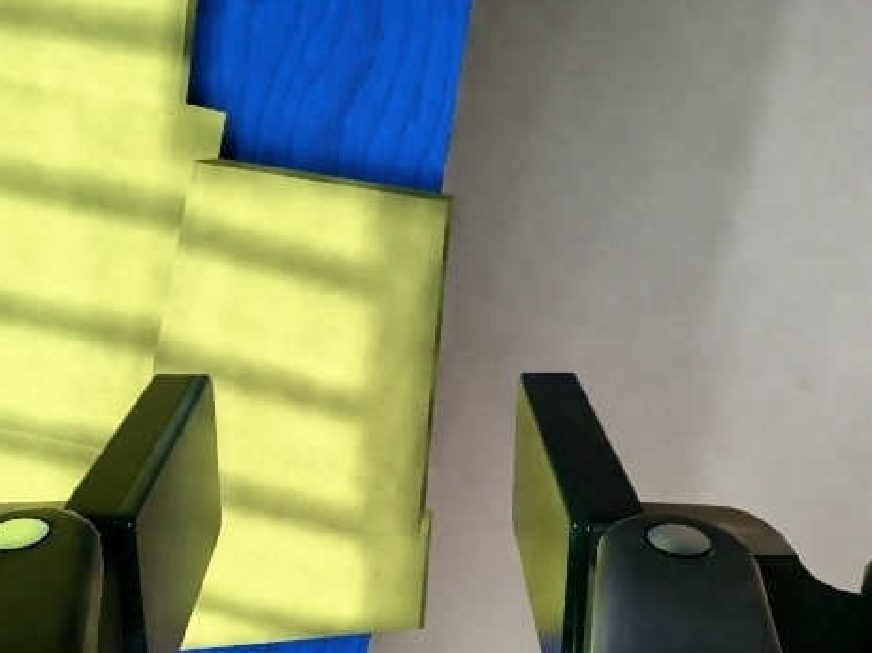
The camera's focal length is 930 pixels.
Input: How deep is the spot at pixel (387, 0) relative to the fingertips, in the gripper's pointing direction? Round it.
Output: 0.08 meters
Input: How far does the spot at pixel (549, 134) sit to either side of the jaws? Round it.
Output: right 0.05 meters
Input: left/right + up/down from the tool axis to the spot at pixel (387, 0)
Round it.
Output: right 0.00 meters and up 0.06 meters
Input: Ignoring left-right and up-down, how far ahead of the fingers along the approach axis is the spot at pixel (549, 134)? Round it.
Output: 0.18 meters
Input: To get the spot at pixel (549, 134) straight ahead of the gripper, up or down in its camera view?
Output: up
